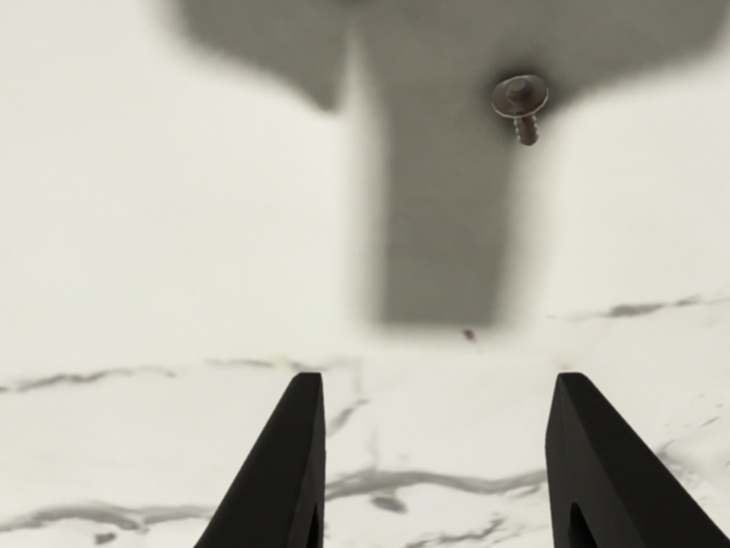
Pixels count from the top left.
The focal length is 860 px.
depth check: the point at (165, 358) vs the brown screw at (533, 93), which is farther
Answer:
The point at (165, 358)
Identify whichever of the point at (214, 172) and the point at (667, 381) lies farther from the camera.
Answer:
The point at (667, 381)
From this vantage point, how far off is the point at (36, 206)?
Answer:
145 millimeters
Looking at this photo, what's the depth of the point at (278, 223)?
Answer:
145 millimeters
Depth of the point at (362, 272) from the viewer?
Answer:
152 millimeters
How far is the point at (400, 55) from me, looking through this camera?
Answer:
124 millimeters
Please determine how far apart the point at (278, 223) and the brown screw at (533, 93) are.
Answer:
48 millimeters
